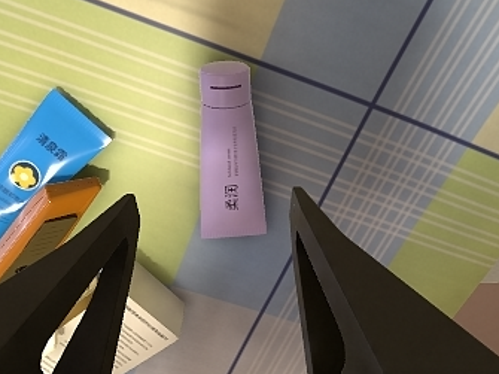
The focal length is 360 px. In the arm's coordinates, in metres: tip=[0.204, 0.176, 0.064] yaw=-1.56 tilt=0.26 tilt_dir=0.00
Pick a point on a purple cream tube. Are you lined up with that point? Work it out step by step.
Purple cream tube: at (239, 209)
Going straight down, the gripper lands at: (223, 129)
Gap right in the picture ≈ 0.008 m
Gap up in the picture ≈ -0.060 m
Picture right, in the arm's axes = (cos(yaw), sin(yaw)) = (cos(-1.56), sin(-1.56)) = (0.011, -1.000)
Picture up, in the arm's axes = (-sin(yaw), cos(yaw)) = (1.000, 0.011)
Move = gap right × picture right + gap up × picture up = 0.008 × (0.011, -1.000) + (-0.060) × (1.000, 0.011) = (-0.060, -0.009) m
Goal = tip + move = (0.204, 0.176) + (-0.060, -0.009) = (0.144, 0.167) m
Length of the move = √((-0.060)² + (-0.009)²) = 0.061 m
Lined up (within 0.02 m)? 0.061 ≥ 0.02, so no
